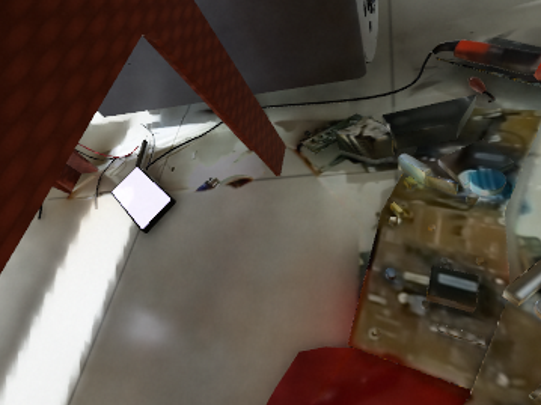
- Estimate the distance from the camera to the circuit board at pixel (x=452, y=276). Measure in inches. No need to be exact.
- 11 inches.
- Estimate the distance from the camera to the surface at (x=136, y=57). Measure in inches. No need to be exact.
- 19 inches.
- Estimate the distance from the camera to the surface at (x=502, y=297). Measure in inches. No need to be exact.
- 10 inches.
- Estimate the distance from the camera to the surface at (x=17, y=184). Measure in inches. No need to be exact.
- 6 inches.
